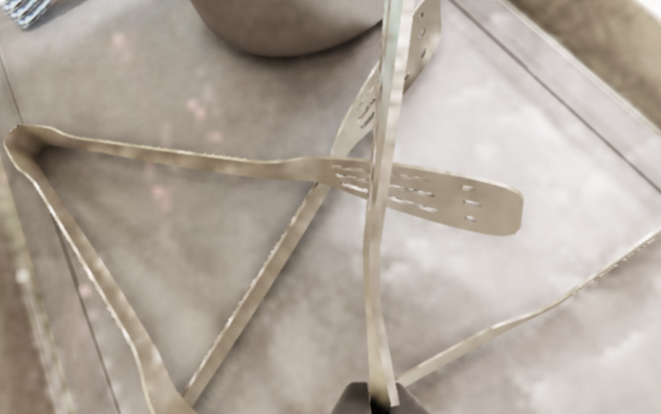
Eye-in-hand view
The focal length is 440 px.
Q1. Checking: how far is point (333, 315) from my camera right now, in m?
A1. about 0.223 m

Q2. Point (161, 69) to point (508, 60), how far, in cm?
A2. about 23.0 cm

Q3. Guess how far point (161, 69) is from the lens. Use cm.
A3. about 31.7 cm

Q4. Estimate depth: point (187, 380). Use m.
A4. about 0.226 m

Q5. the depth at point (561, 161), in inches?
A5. about 9.0 in

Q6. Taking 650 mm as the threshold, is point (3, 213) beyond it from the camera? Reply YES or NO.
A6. NO

